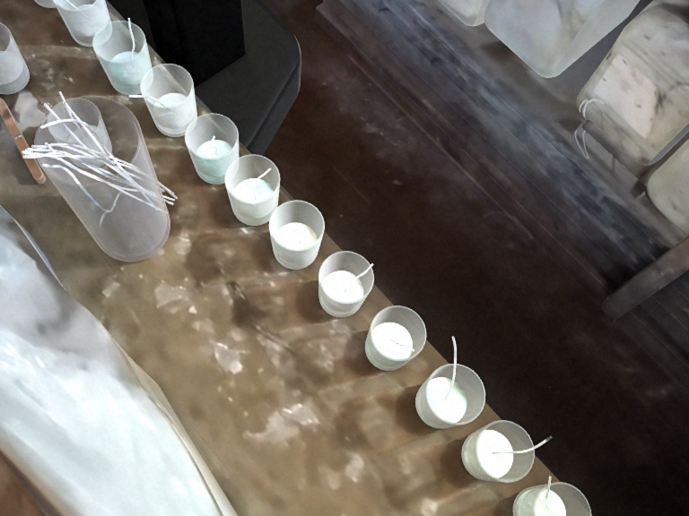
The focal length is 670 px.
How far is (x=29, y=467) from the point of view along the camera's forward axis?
50.2 cm

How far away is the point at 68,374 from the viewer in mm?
567

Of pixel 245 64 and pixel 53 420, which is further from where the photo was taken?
pixel 245 64

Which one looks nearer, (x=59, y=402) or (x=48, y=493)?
(x=48, y=493)

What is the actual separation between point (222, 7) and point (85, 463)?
110.6cm

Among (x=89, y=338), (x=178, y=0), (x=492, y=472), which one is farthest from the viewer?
(x=178, y=0)

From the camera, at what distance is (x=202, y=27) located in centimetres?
139.8

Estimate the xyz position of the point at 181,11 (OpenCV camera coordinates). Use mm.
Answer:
(-320, -486, 1315)

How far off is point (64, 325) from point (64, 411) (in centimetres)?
7.9

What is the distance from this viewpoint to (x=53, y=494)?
0.500 meters

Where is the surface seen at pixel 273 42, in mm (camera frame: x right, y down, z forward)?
(-172, -521, 1613)

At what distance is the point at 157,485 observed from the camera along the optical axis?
54.4 centimetres

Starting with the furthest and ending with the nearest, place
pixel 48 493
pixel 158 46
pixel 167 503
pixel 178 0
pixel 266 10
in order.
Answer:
pixel 266 10
pixel 158 46
pixel 178 0
pixel 167 503
pixel 48 493

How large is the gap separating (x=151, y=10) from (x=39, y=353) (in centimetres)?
105.5

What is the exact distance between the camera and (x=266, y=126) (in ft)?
5.126

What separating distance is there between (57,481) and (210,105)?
116.0 cm

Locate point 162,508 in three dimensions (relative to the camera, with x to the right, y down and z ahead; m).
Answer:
(-0.146, 0.201, 0.536)

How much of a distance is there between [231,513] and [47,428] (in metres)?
0.183

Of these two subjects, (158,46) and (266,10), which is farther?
(266,10)

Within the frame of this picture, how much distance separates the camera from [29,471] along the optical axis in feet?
1.642

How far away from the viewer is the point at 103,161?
668 mm

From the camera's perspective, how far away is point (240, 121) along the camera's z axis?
1.533 metres

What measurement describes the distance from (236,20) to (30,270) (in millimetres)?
1015
